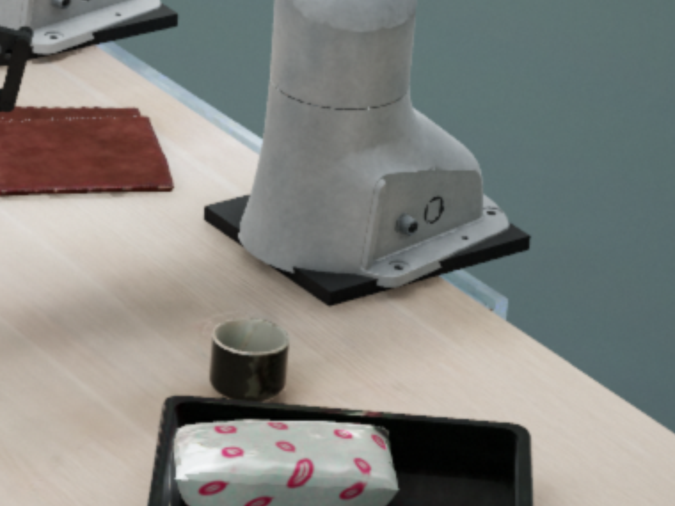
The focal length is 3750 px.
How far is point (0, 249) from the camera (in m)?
2.976
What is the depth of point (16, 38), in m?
2.696
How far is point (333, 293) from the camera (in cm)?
291.9
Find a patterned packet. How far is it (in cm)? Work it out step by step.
Location: (214, 474)
Opposite edges: (175, 465), (396, 472)
Apparent span = sqrt((396 - 175)^2 + (472 - 465)^2) = 221 px
Actual span ≈ 15.5 cm
Depth = focal length * actual span / apparent span = 3750 * 15.5 / 221 = 263.0 cm
